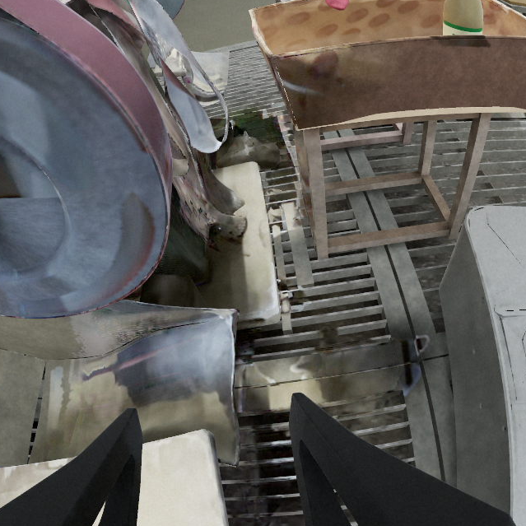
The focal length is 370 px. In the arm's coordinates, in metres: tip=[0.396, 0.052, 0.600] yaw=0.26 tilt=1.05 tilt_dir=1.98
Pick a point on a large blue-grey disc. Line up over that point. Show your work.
Large blue-grey disc: at (58, 155)
Spot straight below the gripper: (302, 486)
Offset right in the picture ≈ -0.084 m
Offset up in the picture ≈ 0.148 m
Picture right, in the arm's axes = (cos(yaw), sin(yaw)) = (cos(0.26), sin(0.26)) = (0.966, 0.257)
Picture up, in the arm's axes = (-sin(yaw), cos(yaw)) = (-0.257, 0.966)
Move = offset right × picture right + offset up × picture up = -0.084 × (0.966, 0.257) + 0.148 × (-0.257, 0.966) = (-0.119, 0.121) m
Goal = tip + move = (0.396, 0.052) + (-0.119, 0.121) = (0.277, 0.173) m
Length of the move = √((-0.119)² + 0.121²) = 0.170 m
Already lined up (within 0.02 m)? 0.170 ≥ 0.02, so no
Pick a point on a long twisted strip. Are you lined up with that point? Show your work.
Long twisted strip: at (197, 118)
Spot straight below the gripper: (302, 486)
Offset right in the picture ≈ -0.041 m
Offset up in the picture ≈ 0.408 m
Picture right, in the arm's axes = (cos(yaw), sin(yaw)) = (cos(0.26), sin(0.26)) = (0.966, 0.257)
Picture up, in the arm's axes = (-sin(yaw), cos(yaw)) = (-0.257, 0.966)
Move = offset right × picture right + offset up × picture up = -0.041 × (0.966, 0.257) + 0.408 × (-0.257, 0.966) = (-0.144, 0.384) m
Goal = tip + move = (0.396, 0.052) + (-0.144, 0.384) = (0.252, 0.436) m
Length of the move = √((-0.144)² + 0.384²) = 0.410 m
Lined up (within 0.02 m)? 0.410 ≥ 0.02, so no
